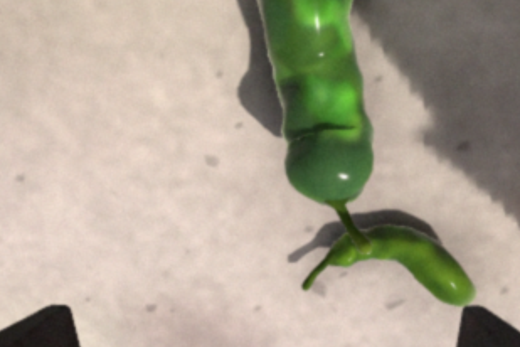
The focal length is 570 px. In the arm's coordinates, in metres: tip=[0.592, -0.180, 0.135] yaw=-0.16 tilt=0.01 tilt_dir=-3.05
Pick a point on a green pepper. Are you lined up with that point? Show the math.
Green pepper: pixel (315, 36)
Where the gripper would land: (291, 90)
Error right in the picture ≈ 0.008 m
Error up in the picture ≈ 0.020 m
Picture right, in the arm's axes = (cos(yaw), sin(yaw)) = (cos(-0.16), sin(-0.16)) = (0.987, -0.159)
Picture up, in the arm's axes = (-sin(yaw), cos(yaw)) = (0.159, 0.987)
Move = error right × picture right + error up × picture up = 0.008 × (0.987, -0.159) + 0.020 × (0.159, 0.987) = (0.011, 0.018) m
Target = tip + move = (0.592, -0.180) + (0.011, 0.018) = (0.603, -0.162) m
Length of the move = √(0.011² + 0.018²) = 0.021 m
Lined up (within 0.02 m)? 0.021 ≥ 0.02, so no
